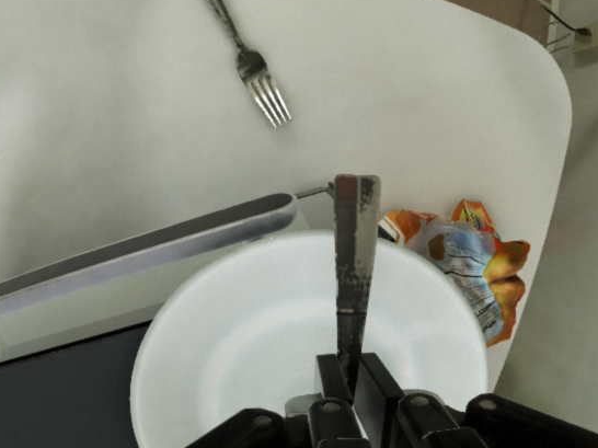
Operator: Where along the depth axis is the spot at column 532, row 139, counting from the camera?
Robot: 436mm
Operator: Between the spot at column 111, row 50 and the silver utensil seen at column 351, row 234, what's the distance?
Robot: 344mm
Operator: closest to cam between the spot at column 209, row 334 and the silver utensil seen at column 351, row 234?
Robot: The silver utensil seen at column 351, row 234
Operator: How far would I have to move to get from the spot at column 238, row 366 to the spot at column 340, row 228 in a straight line?
Robot: 105mm
Operator: Checking: how far is the spot at column 209, row 334 from the spot at column 532, row 139?
Robot: 378mm
Operator: Can you tell how far the spot at column 476, row 29 is from the camera?
Robot: 418mm
Operator: Tell me the distance between the camera and the spot at column 238, row 366.
Robot: 221mm
Operator: Which is the far one, the spot at column 111, row 50 or the spot at column 111, row 434?
Robot: The spot at column 111, row 50
